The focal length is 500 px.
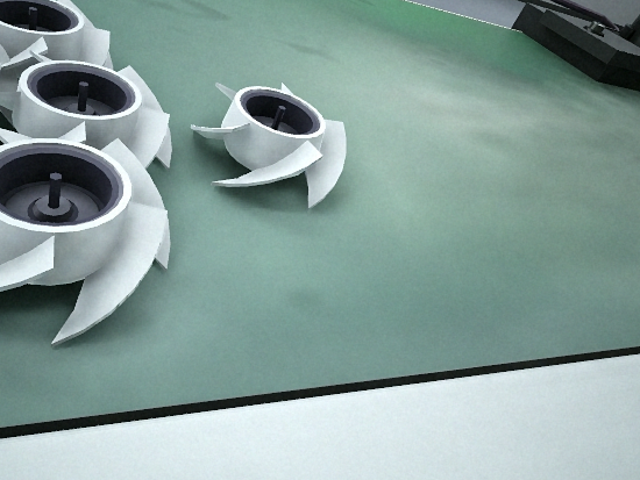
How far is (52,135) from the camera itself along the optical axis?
9.6 centimetres

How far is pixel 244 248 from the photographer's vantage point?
11.1 cm

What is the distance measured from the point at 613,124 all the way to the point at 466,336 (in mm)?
249

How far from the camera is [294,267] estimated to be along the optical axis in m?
0.11

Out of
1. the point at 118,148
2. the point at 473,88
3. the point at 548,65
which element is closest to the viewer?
the point at 118,148

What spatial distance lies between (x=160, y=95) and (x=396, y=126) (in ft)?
0.29

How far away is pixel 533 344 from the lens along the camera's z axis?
12.5 centimetres

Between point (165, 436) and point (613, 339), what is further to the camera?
point (613, 339)

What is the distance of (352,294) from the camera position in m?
0.11

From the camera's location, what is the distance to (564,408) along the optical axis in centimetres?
11.1

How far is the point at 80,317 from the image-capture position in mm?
79

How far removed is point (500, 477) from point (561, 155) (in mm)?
178

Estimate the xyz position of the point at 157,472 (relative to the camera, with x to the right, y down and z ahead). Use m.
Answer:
(-0.023, 0.032, 0.070)

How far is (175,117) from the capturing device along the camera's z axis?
13.9 cm

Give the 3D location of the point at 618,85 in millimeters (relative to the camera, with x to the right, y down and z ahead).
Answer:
(226, -119, 396)

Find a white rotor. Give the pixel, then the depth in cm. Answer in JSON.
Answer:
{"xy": [109, 205], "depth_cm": 8.2}

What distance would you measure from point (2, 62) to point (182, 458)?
10.1cm

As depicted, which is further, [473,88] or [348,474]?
[473,88]
